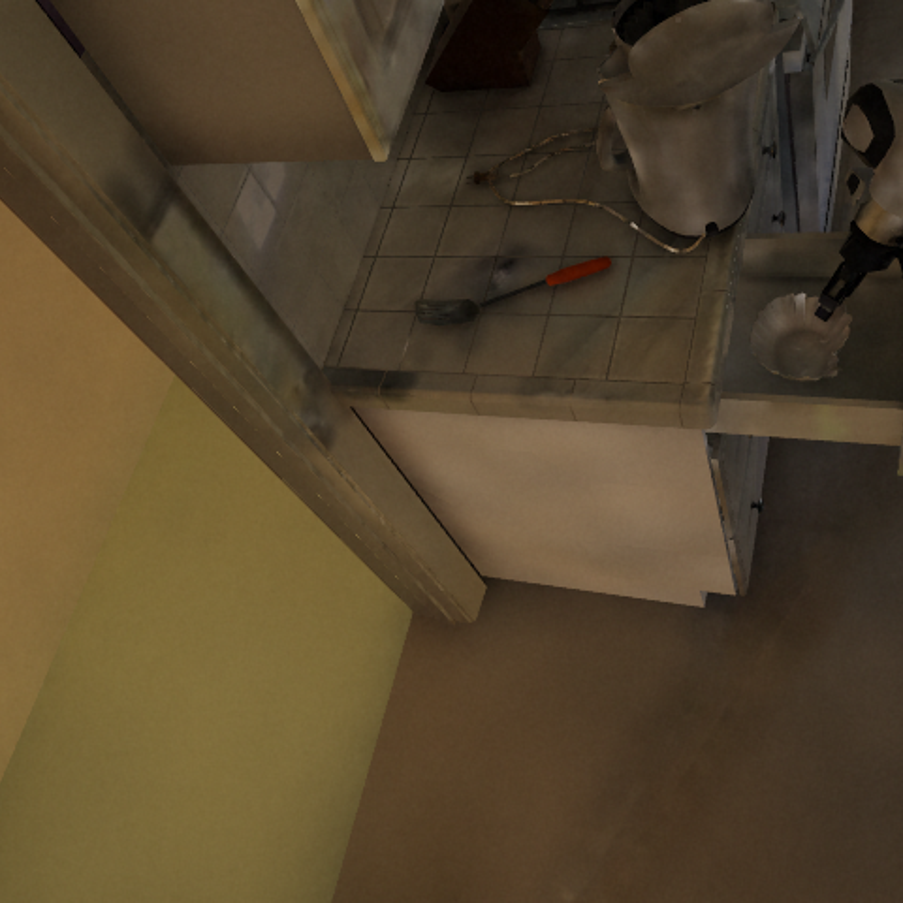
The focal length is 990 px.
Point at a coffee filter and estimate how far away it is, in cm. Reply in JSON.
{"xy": [792, 341], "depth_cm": 149.7}
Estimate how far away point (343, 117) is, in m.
1.079
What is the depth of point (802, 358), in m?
1.483
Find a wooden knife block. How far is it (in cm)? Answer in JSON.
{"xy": [478, 29], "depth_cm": 169.3}
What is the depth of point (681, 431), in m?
1.492
